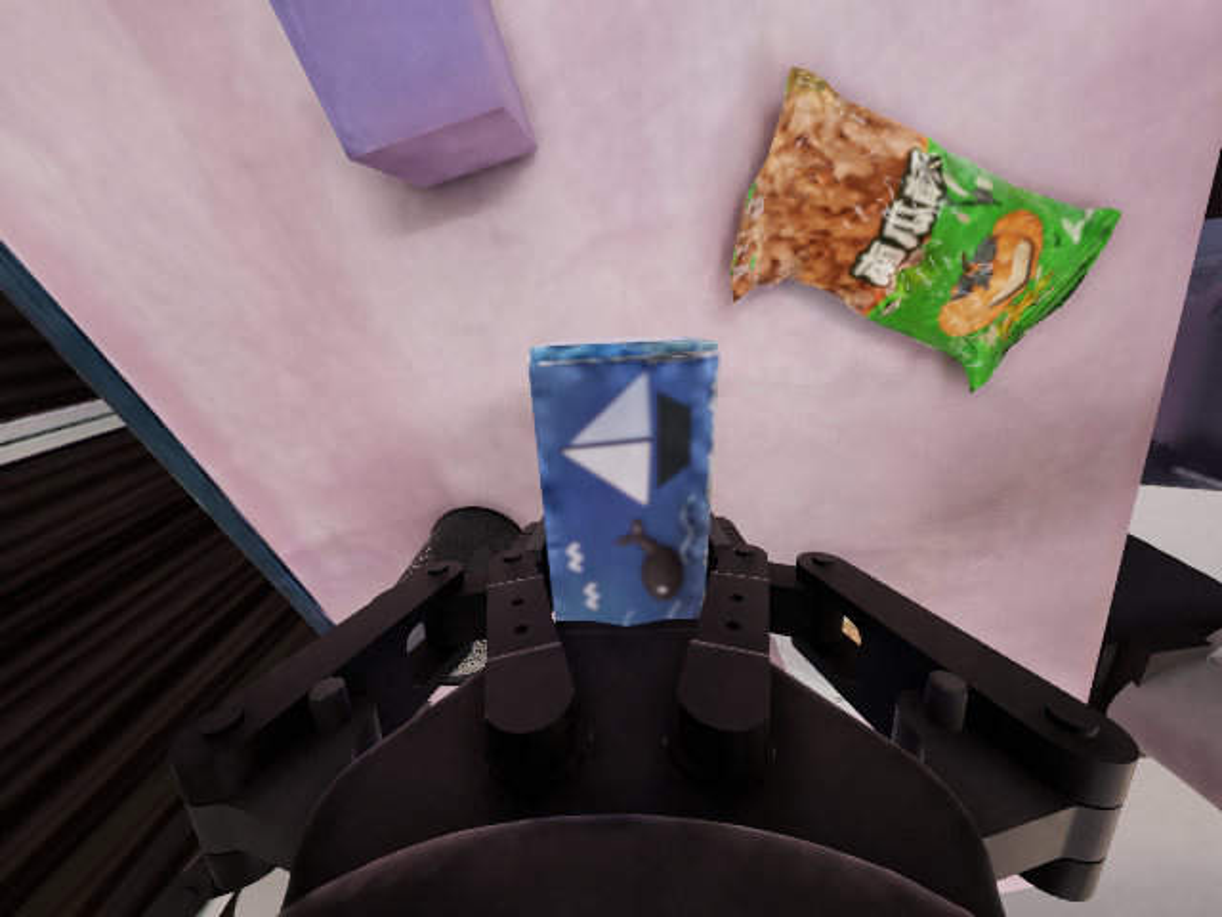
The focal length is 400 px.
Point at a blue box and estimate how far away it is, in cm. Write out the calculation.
Position in the image: (653, 392)
Endpoints: (540, 481), (712, 481)
Span in the image = 712 - 540 = 172 px
Actual span: about 4.7 cm
Distance = focal length * actual span / span in the image = 400 * 4.7 / 172 = 10.9 cm
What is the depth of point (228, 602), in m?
0.568
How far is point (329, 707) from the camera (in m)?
0.066
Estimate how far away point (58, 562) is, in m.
0.450
